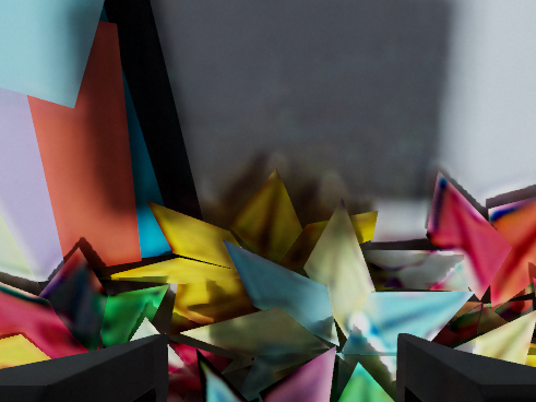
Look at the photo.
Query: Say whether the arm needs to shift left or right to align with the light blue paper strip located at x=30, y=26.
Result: left
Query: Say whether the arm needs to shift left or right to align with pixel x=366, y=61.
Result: right
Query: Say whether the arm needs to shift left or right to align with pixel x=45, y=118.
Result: left
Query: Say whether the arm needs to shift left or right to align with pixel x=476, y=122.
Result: right
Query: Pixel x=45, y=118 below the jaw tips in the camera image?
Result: no
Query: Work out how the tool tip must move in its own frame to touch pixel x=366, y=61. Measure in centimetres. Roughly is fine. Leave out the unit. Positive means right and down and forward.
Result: [2, -6, 6]
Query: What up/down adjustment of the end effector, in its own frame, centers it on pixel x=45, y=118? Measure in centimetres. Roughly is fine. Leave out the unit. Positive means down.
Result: -5
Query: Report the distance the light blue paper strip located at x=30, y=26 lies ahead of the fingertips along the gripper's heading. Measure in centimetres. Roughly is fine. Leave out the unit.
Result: 4
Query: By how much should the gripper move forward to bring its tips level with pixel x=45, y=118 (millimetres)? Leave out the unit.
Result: 58
